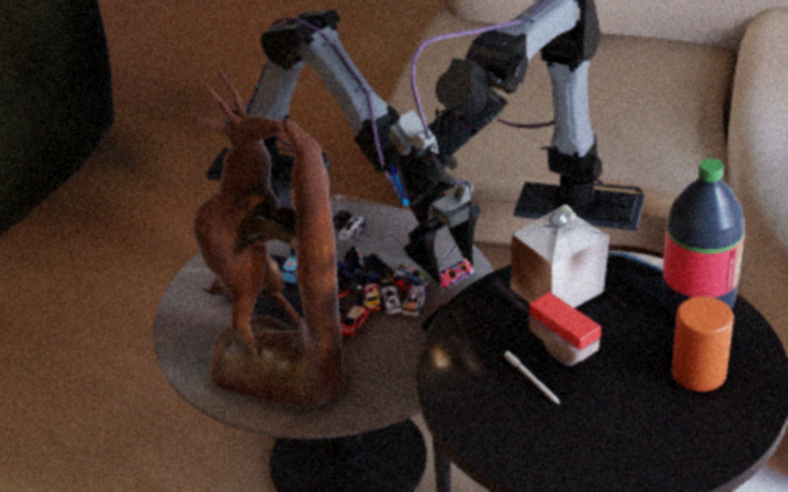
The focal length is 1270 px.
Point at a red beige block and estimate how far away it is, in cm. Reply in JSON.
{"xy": [579, 340], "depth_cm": 168.6}
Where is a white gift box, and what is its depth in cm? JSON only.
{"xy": [570, 266], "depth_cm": 177.9}
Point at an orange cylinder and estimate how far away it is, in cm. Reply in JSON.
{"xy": [702, 355], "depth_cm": 164.6}
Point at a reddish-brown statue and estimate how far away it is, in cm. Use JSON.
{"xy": [227, 236], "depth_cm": 185.7}
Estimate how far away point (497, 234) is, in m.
2.815
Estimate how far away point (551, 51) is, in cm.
207.4
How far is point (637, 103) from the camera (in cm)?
277.0
